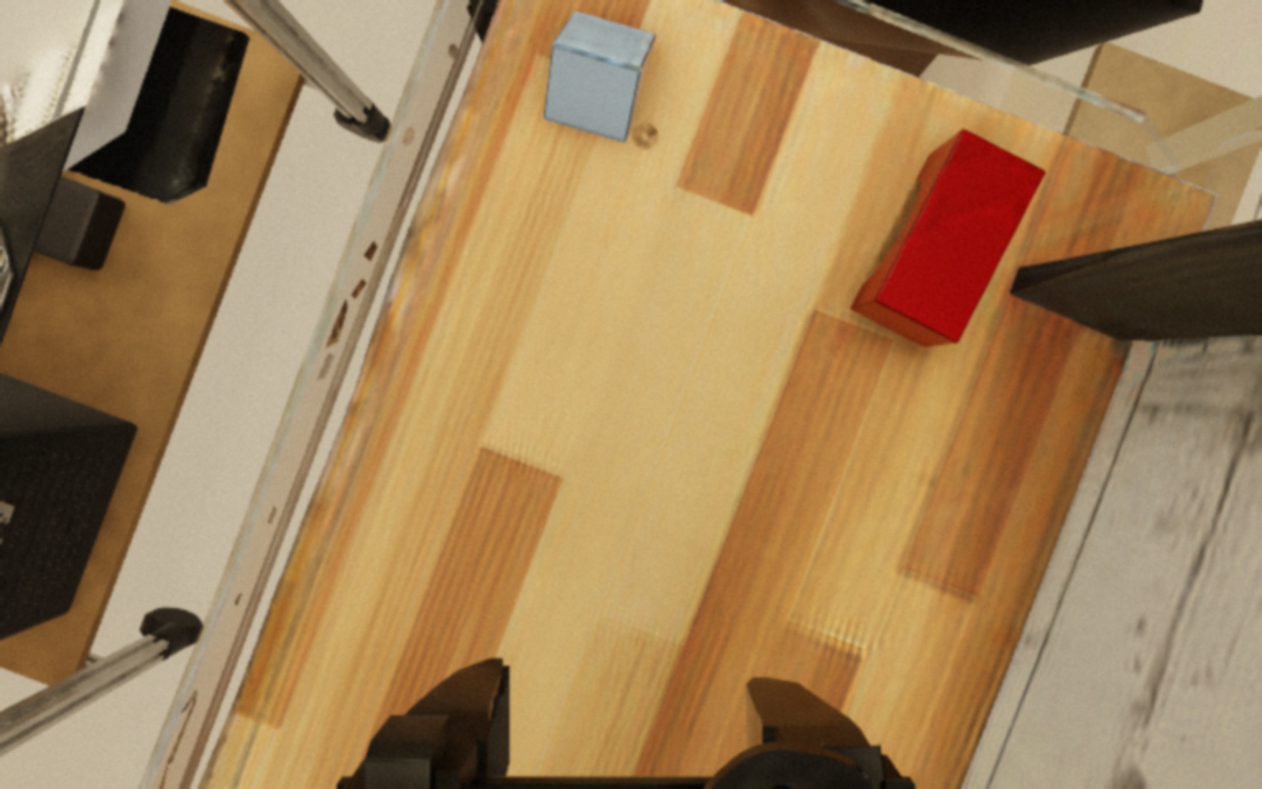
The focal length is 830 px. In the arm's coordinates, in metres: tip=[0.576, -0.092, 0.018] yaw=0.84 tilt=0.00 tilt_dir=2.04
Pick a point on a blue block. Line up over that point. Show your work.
Blue block: at (608, 91)
Spot straight below the gripper: (628, 595)
Error right in the picture ≈ -0.007 m
Error up in the picture ≈ 0.168 m
Picture right, in the arm's axes = (cos(yaw), sin(yaw)) = (cos(0.84), sin(0.84)) = (0.667, 0.745)
Picture up, in the arm's axes = (-sin(yaw), cos(yaw)) = (-0.745, 0.667)
Move = error right × picture right + error up × picture up = -0.007 × (0.667, 0.745) + 0.168 × (-0.745, 0.667) = (-0.130, 0.107) m
Goal = tip + move = (0.576, -0.092) + (-0.130, 0.107) = (0.446, 0.015) m
Distance to move = √((-0.130)² + 0.107²) = 0.168 m
Lined up already (within 0.02 m)? 0.168 ≥ 0.02, so no
